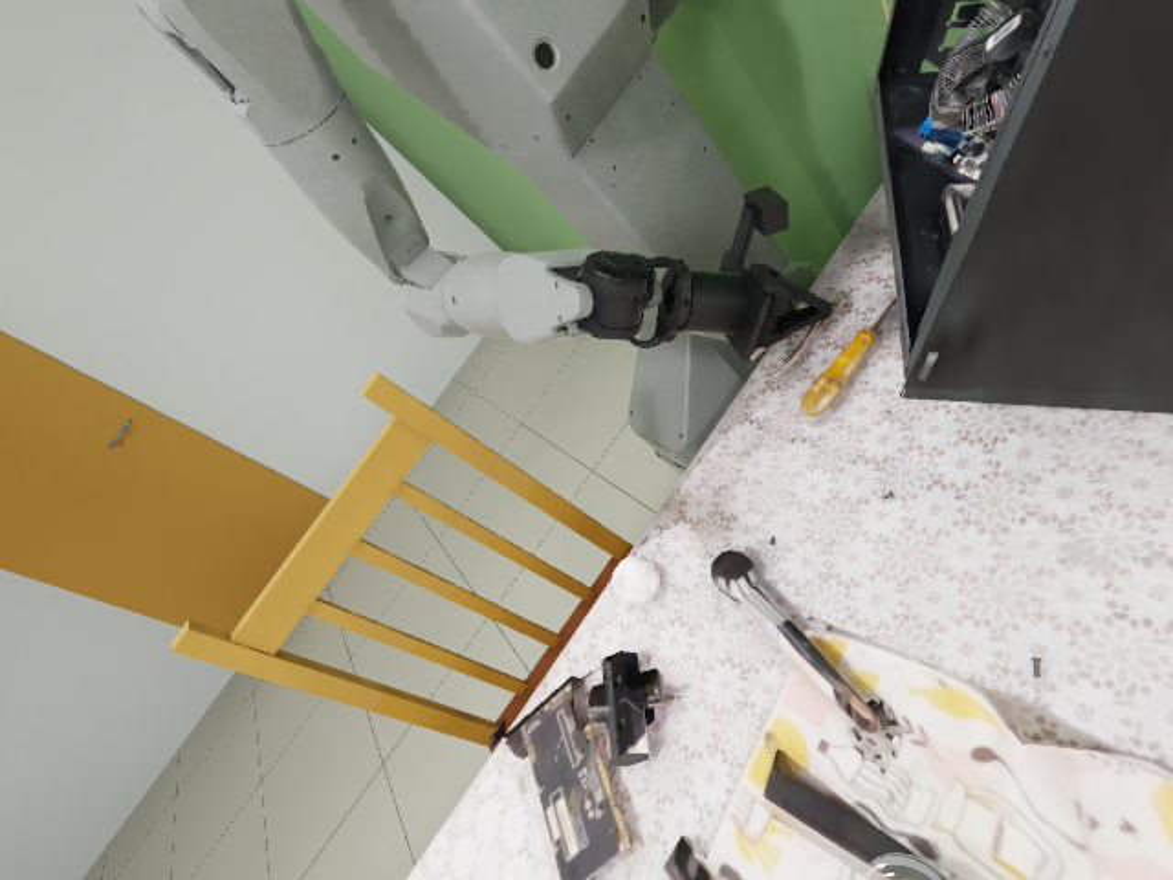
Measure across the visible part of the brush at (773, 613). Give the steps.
Physical size ≈ 16.6 cm
Opposite edges: (716, 556), (879, 719)
Size in pixels = √((879 − 716)² + (719 − 556)²) = 231 px
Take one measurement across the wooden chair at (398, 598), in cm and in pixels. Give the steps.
Physical size ≈ 43.0 cm
Opposite edges: (330, 700), (498, 454)
Size in pixels = √((498 − 330)² + (700 − 454)²) = 298 px
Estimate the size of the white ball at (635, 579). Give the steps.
Physical size ≈ 4.4 cm
Opposite edges: (635, 555), (635, 603)
Size in pixels = 603 − 555 = 48 px
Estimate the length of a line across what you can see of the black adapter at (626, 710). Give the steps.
Physical size ≈ 5.7 cm
Opposite edges: (588, 691), (650, 722)
Size in pixels = √((650 − 588)² + (722 − 691)²) = 69 px
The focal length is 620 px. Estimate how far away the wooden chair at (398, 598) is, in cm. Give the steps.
Distance from the camera = focal length × physical size ÷ size in pixels = 620 × 43.0 ÷ 298 = 89.5 cm
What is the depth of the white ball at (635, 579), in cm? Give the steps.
Distance from the camera = focal length × physical size ÷ size in pixels = 620 × 4.4 ÷ 48 = 56.8 cm
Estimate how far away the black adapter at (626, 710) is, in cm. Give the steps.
Distance from the camera = focal length × physical size ÷ size in pixels = 620 × 5.7 ÷ 69 = 51.2 cm
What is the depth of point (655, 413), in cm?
130.4
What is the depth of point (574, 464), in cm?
206.9
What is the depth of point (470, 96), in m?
0.767
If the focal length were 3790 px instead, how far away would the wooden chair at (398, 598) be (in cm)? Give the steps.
Distance from the camera = focal length × physical size ÷ size in pixels = 3790 × 43.0 ÷ 298 = 546.9 cm
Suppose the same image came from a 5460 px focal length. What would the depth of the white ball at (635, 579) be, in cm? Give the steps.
Distance from the camera = focal length × physical size ÷ size in pixels = 5460 × 4.4 ÷ 48 = 500.5 cm
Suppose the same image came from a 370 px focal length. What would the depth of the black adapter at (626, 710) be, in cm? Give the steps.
Distance from the camera = focal length × physical size ÷ size in pixels = 370 × 5.7 ÷ 69 = 30.6 cm
